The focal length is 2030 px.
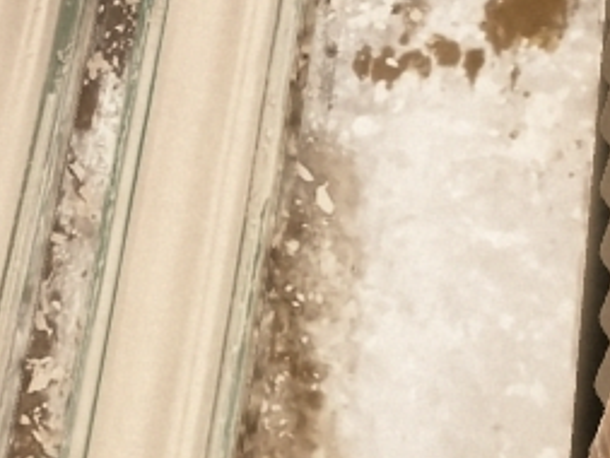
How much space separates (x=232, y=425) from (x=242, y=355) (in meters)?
0.051

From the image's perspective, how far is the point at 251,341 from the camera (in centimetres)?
143.5

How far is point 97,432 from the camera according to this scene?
1404mm

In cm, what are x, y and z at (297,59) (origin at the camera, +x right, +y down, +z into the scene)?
(-0.5, -12.7, 151.8)

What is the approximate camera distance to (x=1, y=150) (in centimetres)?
148.3

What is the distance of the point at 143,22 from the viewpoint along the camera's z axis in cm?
152.8

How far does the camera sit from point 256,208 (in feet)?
4.824

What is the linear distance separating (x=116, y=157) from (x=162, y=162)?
0.128 feet

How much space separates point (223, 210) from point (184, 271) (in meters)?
0.055

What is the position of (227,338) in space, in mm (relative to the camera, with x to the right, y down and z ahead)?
(-54, 77, 1432)

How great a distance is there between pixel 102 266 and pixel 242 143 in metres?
0.136

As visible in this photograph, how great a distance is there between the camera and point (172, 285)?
1.432 m

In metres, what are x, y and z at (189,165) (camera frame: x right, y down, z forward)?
(-0.083, -0.046, 1.466)

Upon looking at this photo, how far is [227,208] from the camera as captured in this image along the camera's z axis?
57.59 inches

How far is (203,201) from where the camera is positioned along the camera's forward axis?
1460 millimetres

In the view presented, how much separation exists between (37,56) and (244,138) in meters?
0.169

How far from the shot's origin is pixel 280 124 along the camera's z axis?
1497 millimetres

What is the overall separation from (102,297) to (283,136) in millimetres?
180
